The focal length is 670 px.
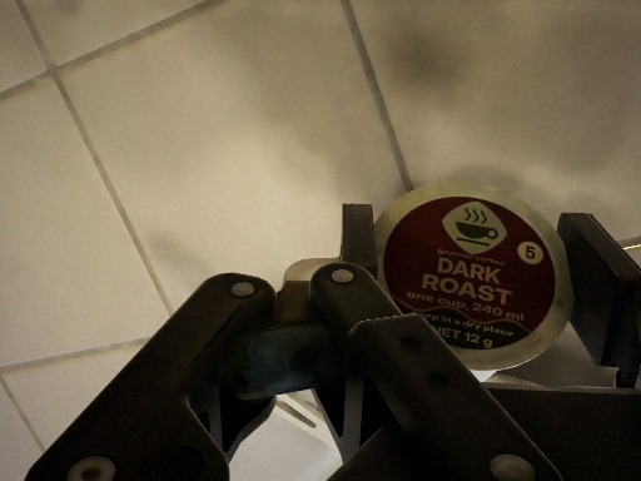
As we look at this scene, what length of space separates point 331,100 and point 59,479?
0.516 feet

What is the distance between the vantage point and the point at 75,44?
23.3 cm

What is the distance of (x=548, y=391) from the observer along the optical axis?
0.100m

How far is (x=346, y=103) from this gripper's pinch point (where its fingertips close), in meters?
0.064

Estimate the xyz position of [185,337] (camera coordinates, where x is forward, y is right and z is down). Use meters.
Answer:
(0.105, -0.021, 0.015)

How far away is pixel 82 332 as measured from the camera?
0.952 ft

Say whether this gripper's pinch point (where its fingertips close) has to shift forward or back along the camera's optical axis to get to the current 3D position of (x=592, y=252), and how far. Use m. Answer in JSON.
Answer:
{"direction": "back", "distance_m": 0.028}

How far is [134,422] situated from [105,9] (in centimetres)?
17.7

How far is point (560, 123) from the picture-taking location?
0.640 feet

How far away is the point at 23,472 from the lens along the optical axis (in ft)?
1.132

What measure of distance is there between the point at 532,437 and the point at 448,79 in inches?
5.23

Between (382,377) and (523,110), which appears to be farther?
(523,110)

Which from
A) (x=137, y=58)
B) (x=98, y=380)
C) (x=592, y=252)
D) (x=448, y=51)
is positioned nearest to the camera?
(x=592, y=252)

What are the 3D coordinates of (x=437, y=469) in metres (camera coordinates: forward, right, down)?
(0.079, 0.014, 0.027)

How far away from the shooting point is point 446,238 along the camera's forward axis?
0.162 metres

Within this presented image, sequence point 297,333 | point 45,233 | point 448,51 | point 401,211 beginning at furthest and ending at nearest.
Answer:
point 45,233 → point 448,51 → point 401,211 → point 297,333

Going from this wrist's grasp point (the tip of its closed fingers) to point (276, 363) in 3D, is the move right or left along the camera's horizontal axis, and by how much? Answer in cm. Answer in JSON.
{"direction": "left", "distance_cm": 4.4}

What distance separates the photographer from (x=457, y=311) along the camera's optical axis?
153 mm

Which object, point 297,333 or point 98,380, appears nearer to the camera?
point 297,333

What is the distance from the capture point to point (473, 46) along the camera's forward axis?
194 mm

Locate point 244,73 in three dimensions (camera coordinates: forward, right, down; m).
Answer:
(0.218, -0.025, -0.055)

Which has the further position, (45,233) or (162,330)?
(45,233)

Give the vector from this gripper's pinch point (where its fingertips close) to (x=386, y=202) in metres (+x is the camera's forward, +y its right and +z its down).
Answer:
(0.048, -0.014, -0.012)

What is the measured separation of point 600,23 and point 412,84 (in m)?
0.054

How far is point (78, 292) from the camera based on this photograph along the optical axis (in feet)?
0.923

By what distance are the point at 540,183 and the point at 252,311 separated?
12.3 centimetres

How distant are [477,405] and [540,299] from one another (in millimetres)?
77
